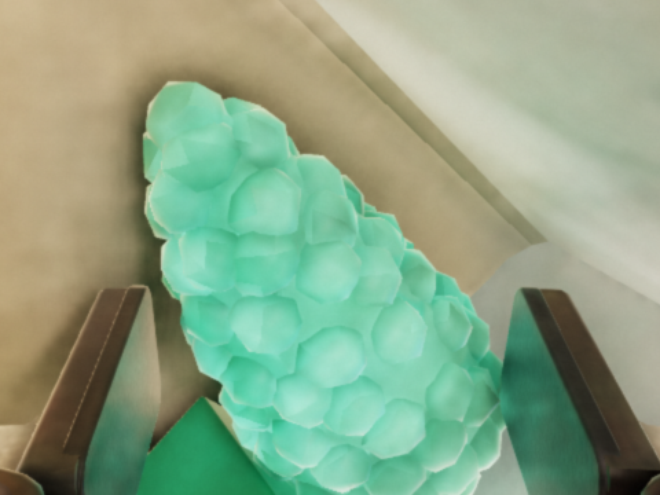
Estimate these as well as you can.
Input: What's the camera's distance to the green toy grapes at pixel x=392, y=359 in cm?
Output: About 10.0 centimetres
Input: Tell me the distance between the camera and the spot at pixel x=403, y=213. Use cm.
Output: About 13.4 centimetres
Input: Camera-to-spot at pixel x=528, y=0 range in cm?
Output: About 5.3 centimetres
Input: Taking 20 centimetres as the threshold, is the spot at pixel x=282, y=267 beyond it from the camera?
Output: Nope
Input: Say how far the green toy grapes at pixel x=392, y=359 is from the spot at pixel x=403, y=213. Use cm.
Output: About 4.0 centimetres
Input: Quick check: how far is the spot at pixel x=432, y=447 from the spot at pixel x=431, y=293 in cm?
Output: About 2.1 centimetres
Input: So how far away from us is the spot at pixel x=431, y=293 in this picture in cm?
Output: About 10.6 centimetres
